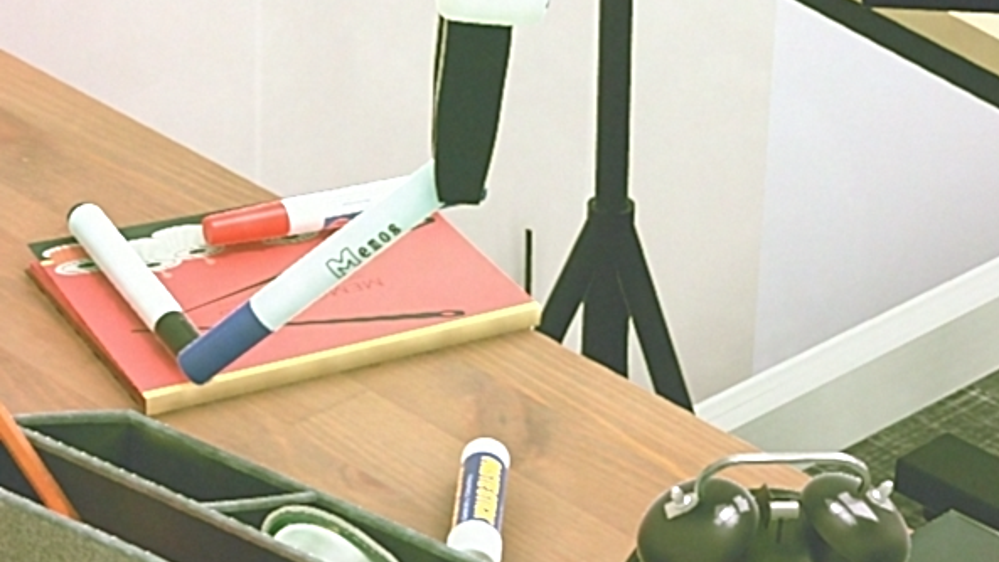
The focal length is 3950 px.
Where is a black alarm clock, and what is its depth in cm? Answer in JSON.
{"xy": [688, 524], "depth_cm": 132.4}
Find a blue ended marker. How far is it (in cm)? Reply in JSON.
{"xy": [312, 283], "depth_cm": 139.0}
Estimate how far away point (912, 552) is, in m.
1.501
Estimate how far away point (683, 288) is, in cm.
285.5
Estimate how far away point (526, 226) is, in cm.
270.1
